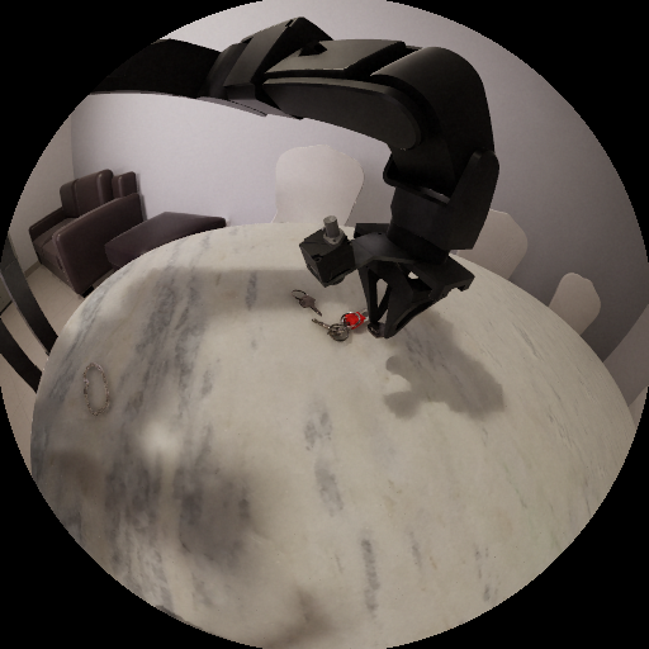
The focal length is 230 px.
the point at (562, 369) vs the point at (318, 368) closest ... The point at (318, 368).
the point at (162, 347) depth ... 235 mm.
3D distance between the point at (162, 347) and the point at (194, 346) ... 45 mm.
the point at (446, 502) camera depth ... 161 mm.
